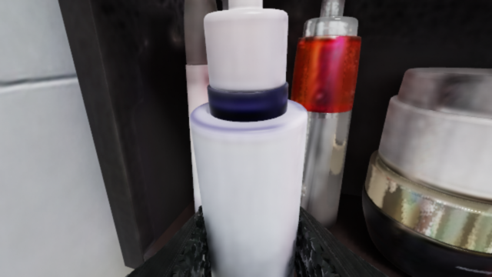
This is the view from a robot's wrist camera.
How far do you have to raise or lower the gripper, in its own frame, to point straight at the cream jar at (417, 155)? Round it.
Up: 2 centimetres.
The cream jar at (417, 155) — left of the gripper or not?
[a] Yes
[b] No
b
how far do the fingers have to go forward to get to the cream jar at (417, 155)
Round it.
2 centimetres.
